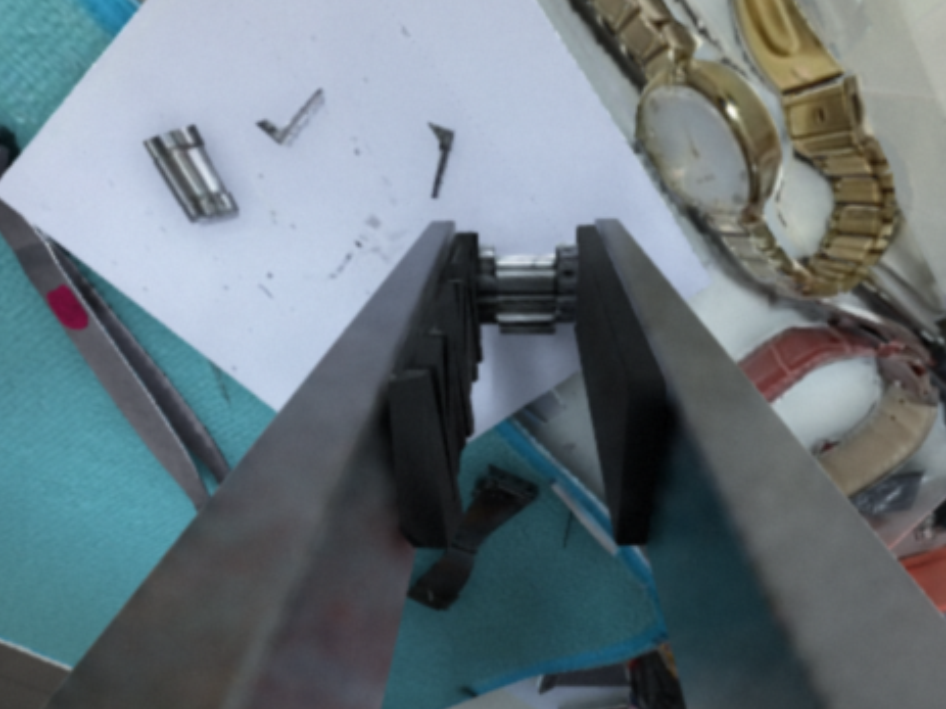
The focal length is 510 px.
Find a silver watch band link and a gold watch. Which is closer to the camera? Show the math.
Silver watch band link: pixel (509, 280), depth ≈ 8.2 cm
Gold watch: pixel (697, 142), depth ≈ 10.5 cm
Comparison: 8.2 < 10.5
Answer: silver watch band link
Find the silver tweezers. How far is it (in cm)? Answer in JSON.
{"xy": [131, 391], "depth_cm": 13.5}
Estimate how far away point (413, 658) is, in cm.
21.4
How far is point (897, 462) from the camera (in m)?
0.153
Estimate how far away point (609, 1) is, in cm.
9.7
